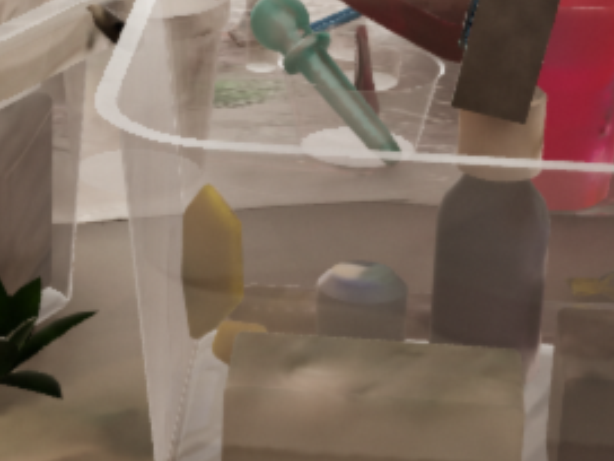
Along the camera's viewing axis, the point at (123, 333) is 780 mm out.
The estimated distance from the point at (80, 450) to the point at (50, 444) is 10 mm.
The camera depth at the point at (32, 317) is 596 mm.
The photo places the point at (80, 450) at a depth of 702 mm.
